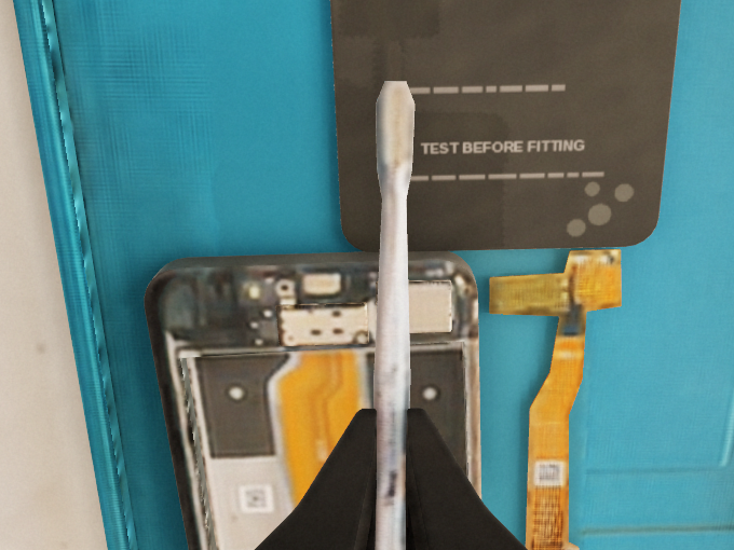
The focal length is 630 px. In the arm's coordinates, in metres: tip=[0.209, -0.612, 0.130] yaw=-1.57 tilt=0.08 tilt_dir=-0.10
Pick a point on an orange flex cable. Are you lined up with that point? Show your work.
Orange flex cable: pixel (590, 273)
Going straight down, the gripper lands at: (391, 333)
Error right in the image ≈ 0.045 m
Error up in the image ≈ 0.013 m
Image right, in the arm's axes = (cos(yaw), sin(yaw)) = (cos(-1.57), sin(-1.57)) = (0.001, -1.000)
Image up, in the arm's axes = (-sin(yaw), cos(yaw)) = (1.000, 0.001)
Move = error right · image right + error up · image up = 0.045 · (0.001, -1.000) + 0.013 · (1.000, 0.001) = (0.013, -0.045) m
Goal = tip + move = (0.209, -0.612) + (0.013, -0.045) = (0.222, -0.657) m
Distance to move = √(0.013² + (-0.045)²) = 0.047 m
Lined up (within 0.02 m)? 0.047 ≥ 0.02, so no
